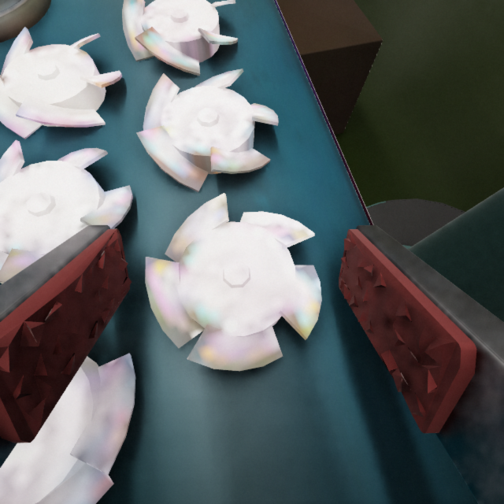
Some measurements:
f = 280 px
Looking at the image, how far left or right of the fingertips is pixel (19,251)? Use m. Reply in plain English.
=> The lateral offset of pixel (19,251) from the gripper fingertips is 0.057 m to the left.
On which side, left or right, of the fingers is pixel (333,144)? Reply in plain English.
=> Horizontally, pixel (333,144) is offset from the gripper to the right.
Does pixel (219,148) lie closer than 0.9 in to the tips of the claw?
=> no
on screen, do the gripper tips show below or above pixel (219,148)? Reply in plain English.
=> In the image, the gripper tips are below pixel (219,148).
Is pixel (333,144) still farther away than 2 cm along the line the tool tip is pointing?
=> yes
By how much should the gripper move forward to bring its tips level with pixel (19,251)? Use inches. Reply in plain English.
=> Along where the gripper points, the separation between its tips and pixel (19,251) is 0.2 in.
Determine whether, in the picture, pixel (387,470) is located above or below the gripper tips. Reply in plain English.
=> In the picture, pixel (387,470) is below the gripper tips.
